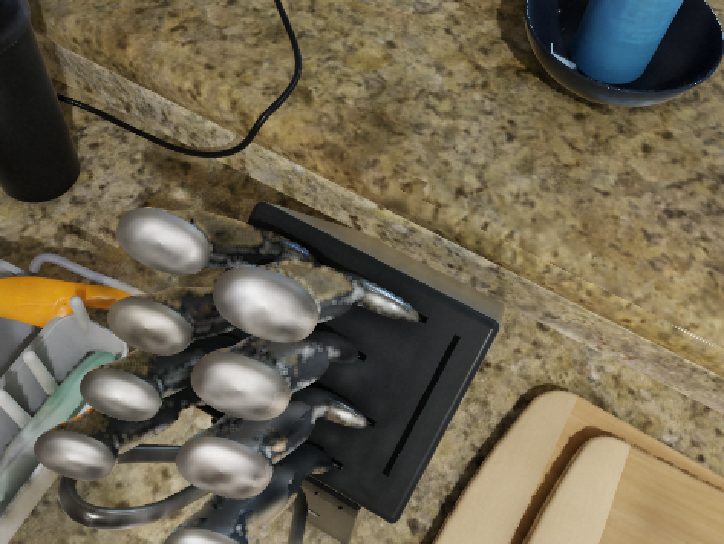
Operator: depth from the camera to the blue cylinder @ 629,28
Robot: 48.7 cm
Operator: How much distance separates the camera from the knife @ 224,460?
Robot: 20.3 cm
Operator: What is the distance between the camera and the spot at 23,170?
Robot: 53.7 cm
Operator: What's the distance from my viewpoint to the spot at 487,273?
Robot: 54.3 cm
